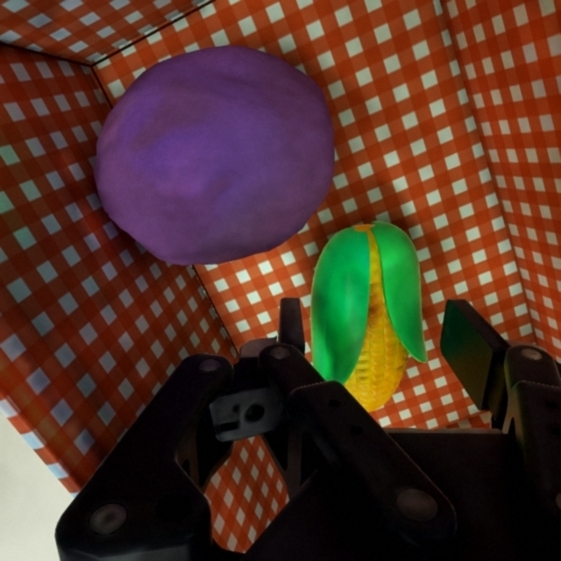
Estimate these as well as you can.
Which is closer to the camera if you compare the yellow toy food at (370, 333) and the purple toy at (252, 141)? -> The closer one is the purple toy.
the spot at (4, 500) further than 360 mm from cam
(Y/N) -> N
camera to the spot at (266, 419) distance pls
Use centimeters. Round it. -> About 12 cm from the camera.
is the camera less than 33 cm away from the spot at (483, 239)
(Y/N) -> Y
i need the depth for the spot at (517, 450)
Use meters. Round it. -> About 0.09 m.
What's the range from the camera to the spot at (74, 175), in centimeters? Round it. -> 15 cm.
